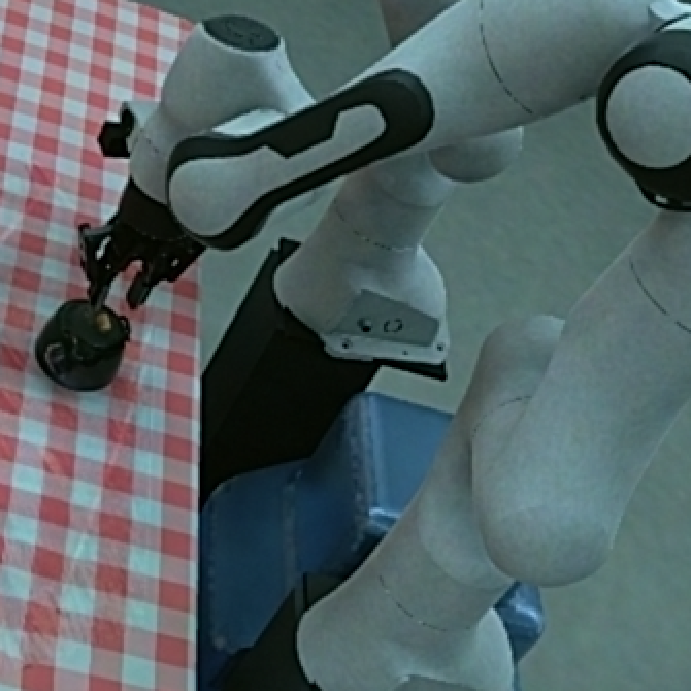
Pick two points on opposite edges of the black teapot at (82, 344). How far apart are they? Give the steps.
Actual span ≈ 9.0 cm
Edges: (41, 329), (123, 360)
Span in pixels = √((123 − 41)² + (360 − 329)²) = 88 px
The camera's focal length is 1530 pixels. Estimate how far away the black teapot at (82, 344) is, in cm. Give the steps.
Distance = focal length × actual span ÷ span in pixels = 1530 × 9.0 ÷ 88 = 156.5 cm
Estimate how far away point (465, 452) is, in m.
1.283
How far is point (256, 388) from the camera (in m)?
1.826
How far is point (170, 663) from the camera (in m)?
1.379
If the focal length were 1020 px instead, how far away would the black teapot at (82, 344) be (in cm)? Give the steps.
Distance = focal length × actual span ÷ span in pixels = 1020 × 9.0 ÷ 88 = 104.3 cm
